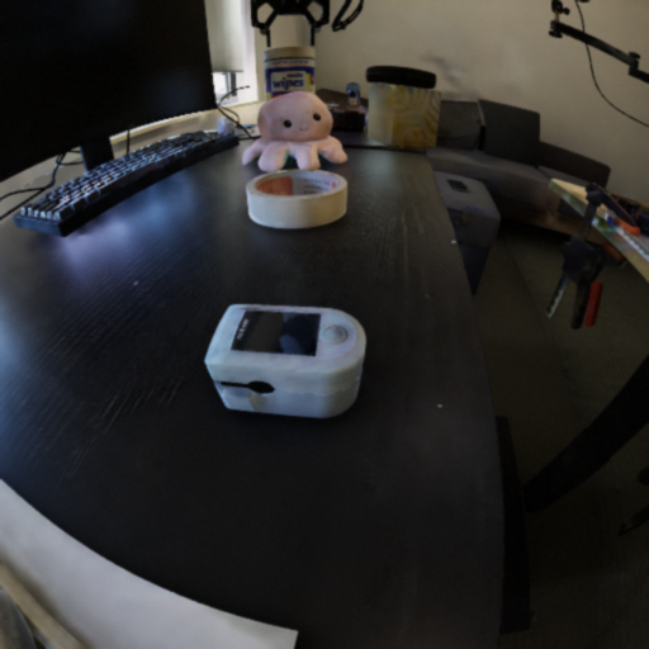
whats closer to the camera pixel (374,278) or the yellow patterned tissue box seen at (396,123)
Answer in a sentence.
Answer:
It's pixel (374,278).
whats closer to the camera pixel (280,404) or pixel (543,437)
Answer in a sentence.
Answer:
It's pixel (280,404).
whats closer to the camera the black case seen at (396,77) or the black keyboard seen at (110,184)
Answer in a sentence.
Answer:
It's the black keyboard.
whats closer to the camera pixel (280,469) or pixel (190,198)
Answer in a sentence.
Answer:
It's pixel (280,469).
whats closer to the camera pixel (136,93) or pixel (100,401)
Answer in a sentence.
Answer:
It's pixel (100,401).
